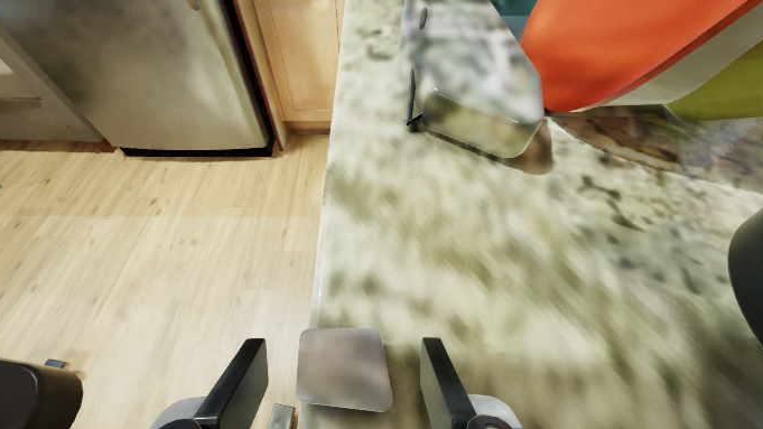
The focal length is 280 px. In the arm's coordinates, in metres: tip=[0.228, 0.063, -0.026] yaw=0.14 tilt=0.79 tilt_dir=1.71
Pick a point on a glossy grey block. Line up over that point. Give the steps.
Glossy grey block: pixel (462, 65)
Where the gripper would land: (346, 356)
Offset right in the image ≈ 0.079 m
Offset up in the image ≈ 0.189 m
Image right, in the arm's axes = (cos(yaw), sin(yaw)) = (cos(0.14), sin(0.14)) = (0.990, 0.140)
Image up, in the arm's axes = (-sin(yaw), cos(yaw)) = (-0.140, 0.990)
Move = offset right × image right + offset up × image up = 0.079 × (0.990, 0.140) + 0.189 × (-0.140, 0.990) = (0.052, 0.198) m
New position = tip + move = (0.228, 0.063) + (0.052, 0.198) = (0.280, 0.261) m
Length of the move = √(0.052² + 0.198²) = 0.205 m
Lined up before moving (within 0.02 m)? 0.205 ≥ 0.02, so no
